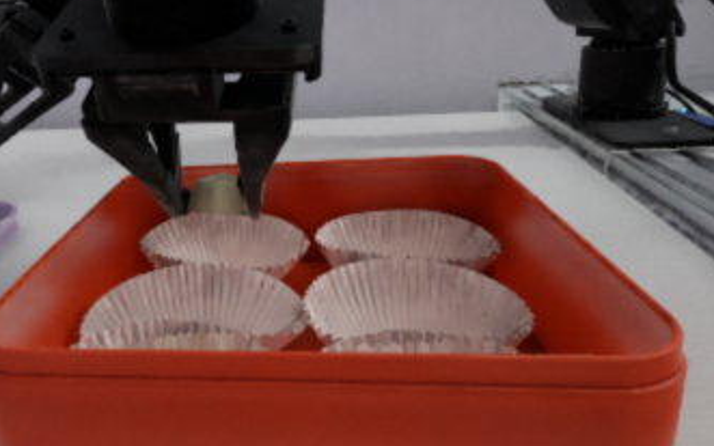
Out of the white paper cup at (410, 229) and the spot at pixel (555, 197), the one further from the camera is the spot at pixel (555, 197).
The distance between the lens and the spot at pixel (182, 440) is 6.0 inches.
Looking through the camera, the spot at pixel (307, 332) is about 10.5 inches away.
The spot at pixel (52, 274) has a depth from the camera of 8.3 inches.
The spot at pixel (57, 253) lies at roughly 8.3 inches from the camera.
Seen from the camera, the spot at pixel (339, 444) lies at a depth of 6.1 inches.
The distance from the camera to the spot at pixel (397, 199) is 12.9 inches.
Measured point to point, the white paper cup at (410, 229) and the spot at pixel (52, 274) are 7.3 inches apart.
